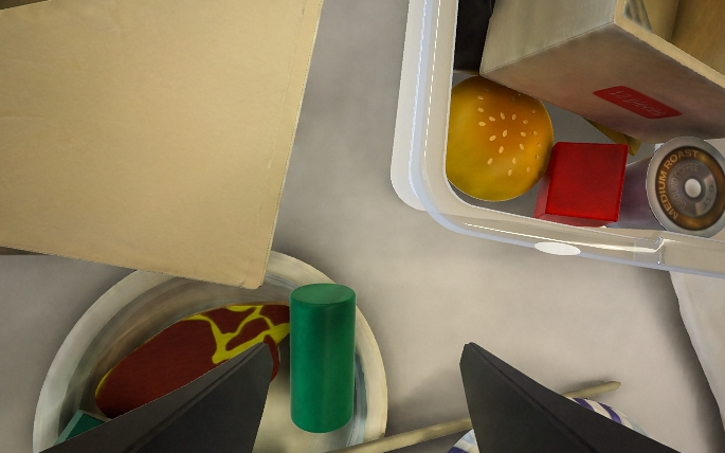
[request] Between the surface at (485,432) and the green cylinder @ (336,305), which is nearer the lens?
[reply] surface at (485,432)
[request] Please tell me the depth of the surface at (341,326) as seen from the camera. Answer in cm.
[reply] 15.9
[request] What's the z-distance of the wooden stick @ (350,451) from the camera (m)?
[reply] 0.171
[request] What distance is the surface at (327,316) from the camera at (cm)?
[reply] 15.6
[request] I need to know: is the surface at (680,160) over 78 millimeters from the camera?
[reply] yes
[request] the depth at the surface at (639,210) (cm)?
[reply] 18.7
